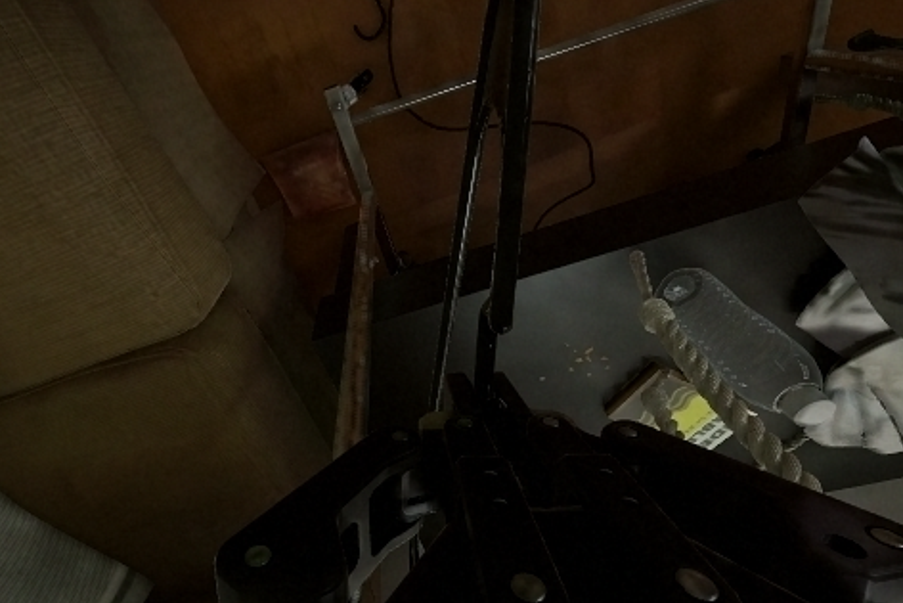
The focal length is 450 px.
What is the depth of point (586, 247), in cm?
50.6
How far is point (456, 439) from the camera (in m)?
0.116
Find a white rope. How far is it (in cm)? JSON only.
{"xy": [741, 427], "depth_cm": 21.4}
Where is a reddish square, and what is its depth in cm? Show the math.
Location: (316, 159)
Endpoints: (281, 190), (344, 166)
Apparent size = sqrt((344 - 281)^2 + (190 - 166)^2) = 67 px
Real size: about 12.8 cm
Depth = focal length * real size / apparent size = 450 * 12.8 / 67 = 86.0 cm
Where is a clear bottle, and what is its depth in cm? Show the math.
Location: (716, 328)
Endpoints: (661, 283), (791, 387)
Apparent size = sqrt((791 - 661)^2 + (387 - 283)^2) = 166 px
Real size: about 16.3 cm
Depth = focal length * real size / apparent size = 450 * 16.3 / 166 = 44.2 cm
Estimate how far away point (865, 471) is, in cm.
69.8
